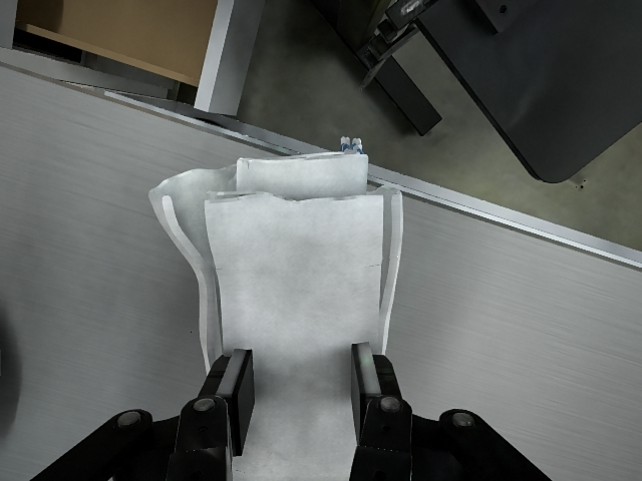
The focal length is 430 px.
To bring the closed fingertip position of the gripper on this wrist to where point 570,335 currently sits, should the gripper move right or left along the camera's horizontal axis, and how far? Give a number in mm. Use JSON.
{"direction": "right", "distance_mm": 225}

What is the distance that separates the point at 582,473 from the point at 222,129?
67.3 cm

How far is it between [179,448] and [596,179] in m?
1.45

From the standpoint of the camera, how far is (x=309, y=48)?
1.18 m

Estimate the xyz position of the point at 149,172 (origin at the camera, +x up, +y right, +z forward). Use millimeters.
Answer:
(54, -136, 343)

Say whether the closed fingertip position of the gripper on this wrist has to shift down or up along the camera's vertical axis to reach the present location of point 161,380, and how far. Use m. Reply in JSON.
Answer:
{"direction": "down", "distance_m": 0.080}

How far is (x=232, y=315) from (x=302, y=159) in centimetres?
6.0

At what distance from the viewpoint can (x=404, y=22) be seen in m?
0.31

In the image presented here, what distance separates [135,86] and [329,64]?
0.53 metres

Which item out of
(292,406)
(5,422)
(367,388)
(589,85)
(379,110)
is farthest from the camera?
(379,110)

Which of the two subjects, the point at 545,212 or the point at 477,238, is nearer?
the point at 477,238

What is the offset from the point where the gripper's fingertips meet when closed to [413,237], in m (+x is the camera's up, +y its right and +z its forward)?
(0.049, 0.083, 0.191)

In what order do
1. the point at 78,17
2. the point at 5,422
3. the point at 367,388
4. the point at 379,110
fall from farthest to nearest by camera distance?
the point at 379,110 → the point at 78,17 → the point at 5,422 → the point at 367,388

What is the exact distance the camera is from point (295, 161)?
151 millimetres

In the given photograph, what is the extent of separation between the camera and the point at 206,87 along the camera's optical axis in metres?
0.55

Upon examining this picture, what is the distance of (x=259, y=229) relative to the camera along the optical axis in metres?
0.14

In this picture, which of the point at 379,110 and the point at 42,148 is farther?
the point at 379,110

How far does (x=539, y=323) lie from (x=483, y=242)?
92mm

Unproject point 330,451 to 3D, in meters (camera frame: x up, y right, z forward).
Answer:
(-0.081, 0.004, 0.165)

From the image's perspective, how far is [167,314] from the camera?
0.37m

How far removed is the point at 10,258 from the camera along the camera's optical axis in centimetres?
36.2

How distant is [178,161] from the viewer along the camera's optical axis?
341mm

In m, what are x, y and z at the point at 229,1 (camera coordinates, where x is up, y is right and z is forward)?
(0.292, -0.112, 0.527)

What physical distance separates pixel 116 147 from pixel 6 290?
0.16 m

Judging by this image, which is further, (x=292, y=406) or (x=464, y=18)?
(x=464, y=18)

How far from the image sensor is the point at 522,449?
408 mm

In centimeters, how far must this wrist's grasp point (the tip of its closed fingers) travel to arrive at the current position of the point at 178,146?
23.5
